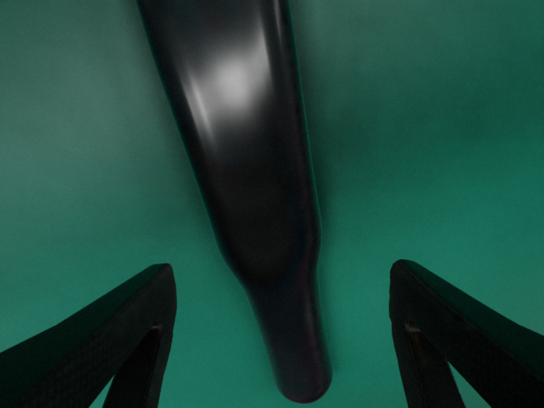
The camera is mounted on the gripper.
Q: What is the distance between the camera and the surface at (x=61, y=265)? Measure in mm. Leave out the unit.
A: 151
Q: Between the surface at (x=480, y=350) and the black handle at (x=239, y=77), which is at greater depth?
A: black handle at (x=239, y=77)
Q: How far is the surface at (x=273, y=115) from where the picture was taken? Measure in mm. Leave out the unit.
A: 110
